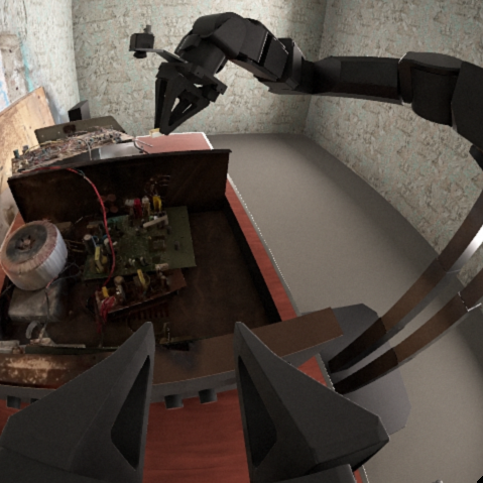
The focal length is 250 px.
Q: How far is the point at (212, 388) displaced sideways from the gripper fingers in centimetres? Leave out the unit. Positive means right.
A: 1.3
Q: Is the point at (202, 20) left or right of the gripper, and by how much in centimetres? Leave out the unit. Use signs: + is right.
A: 1.0
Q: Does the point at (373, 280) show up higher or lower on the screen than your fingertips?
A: higher
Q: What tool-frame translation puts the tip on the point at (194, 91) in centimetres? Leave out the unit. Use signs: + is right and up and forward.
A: [-0.1, 14.7, 26.6]
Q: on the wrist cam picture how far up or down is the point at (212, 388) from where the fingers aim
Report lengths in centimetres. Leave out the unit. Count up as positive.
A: -14.3
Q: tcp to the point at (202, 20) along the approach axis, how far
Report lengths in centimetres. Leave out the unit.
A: 28.0
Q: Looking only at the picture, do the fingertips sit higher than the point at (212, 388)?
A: yes
